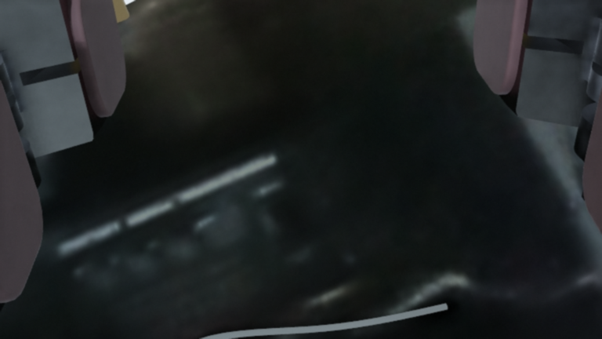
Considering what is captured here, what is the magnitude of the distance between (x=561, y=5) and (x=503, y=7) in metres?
0.015

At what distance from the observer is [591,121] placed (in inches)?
3.93

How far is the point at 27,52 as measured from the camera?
0.339 feet

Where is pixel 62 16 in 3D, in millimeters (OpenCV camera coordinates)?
(-46, -30, 105)

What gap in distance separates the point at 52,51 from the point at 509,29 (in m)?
0.093

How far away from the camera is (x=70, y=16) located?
10.8cm

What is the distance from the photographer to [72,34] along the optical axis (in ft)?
0.356

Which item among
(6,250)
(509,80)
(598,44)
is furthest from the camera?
(509,80)

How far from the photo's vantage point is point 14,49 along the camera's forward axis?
10.2 cm

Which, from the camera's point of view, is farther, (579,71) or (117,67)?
(117,67)

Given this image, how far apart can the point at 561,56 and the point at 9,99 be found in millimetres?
106

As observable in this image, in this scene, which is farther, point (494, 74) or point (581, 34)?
point (494, 74)

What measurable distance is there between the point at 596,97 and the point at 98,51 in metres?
0.100

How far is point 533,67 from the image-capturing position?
111mm

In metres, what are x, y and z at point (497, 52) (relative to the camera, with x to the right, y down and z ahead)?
(0.044, -0.026, 0.121)

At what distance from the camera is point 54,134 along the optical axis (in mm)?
112

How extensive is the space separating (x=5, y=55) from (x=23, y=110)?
11 millimetres

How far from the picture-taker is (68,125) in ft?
0.371

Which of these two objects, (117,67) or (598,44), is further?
(117,67)

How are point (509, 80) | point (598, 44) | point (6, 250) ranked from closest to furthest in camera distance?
point (6, 250) → point (598, 44) → point (509, 80)

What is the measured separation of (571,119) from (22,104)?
111mm

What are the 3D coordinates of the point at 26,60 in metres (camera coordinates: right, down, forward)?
(-0.053, -0.021, 0.104)

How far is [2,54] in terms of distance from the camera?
0.100m
